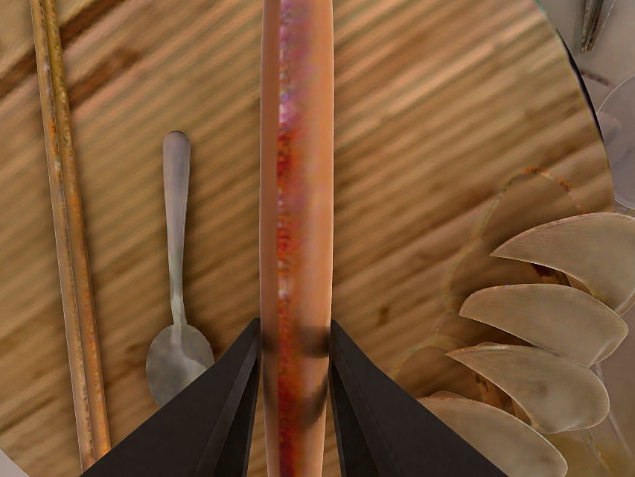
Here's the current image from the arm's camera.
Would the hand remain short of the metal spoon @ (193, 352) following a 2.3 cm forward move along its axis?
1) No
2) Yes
1
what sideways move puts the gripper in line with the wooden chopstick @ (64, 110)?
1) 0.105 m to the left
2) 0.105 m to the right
1
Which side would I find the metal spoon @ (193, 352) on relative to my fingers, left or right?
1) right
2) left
2
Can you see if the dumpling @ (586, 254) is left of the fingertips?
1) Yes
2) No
2
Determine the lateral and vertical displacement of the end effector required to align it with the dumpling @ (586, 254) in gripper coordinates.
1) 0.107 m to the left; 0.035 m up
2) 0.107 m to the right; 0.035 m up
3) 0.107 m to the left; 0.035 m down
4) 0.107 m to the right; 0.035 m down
2
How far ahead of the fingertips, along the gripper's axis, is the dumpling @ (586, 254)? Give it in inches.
0.2 in
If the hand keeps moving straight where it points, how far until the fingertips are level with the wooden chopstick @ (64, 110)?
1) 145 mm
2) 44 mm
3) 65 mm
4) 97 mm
2
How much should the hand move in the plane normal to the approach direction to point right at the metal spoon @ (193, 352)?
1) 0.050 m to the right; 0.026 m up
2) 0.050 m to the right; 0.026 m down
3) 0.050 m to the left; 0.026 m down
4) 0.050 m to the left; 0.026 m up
3
